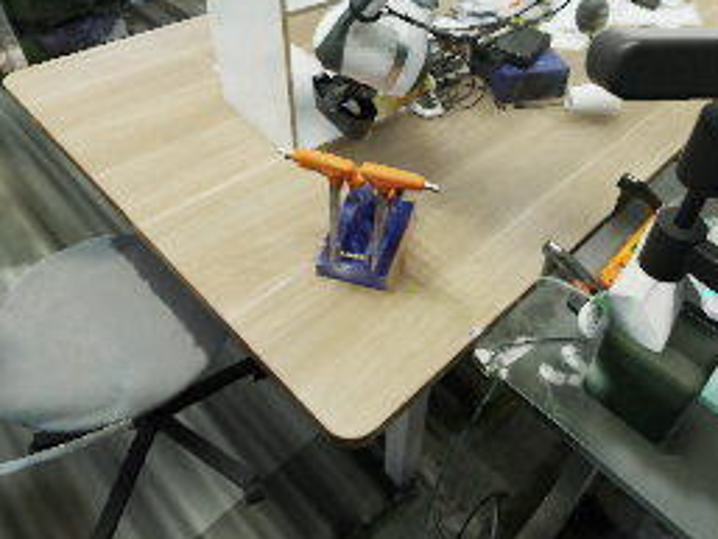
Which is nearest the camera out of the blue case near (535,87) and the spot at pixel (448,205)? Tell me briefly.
The spot at pixel (448,205) is closest.
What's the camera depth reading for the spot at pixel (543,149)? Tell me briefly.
It's 1208 millimeters away.
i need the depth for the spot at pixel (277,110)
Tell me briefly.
1123 millimeters, roughly.
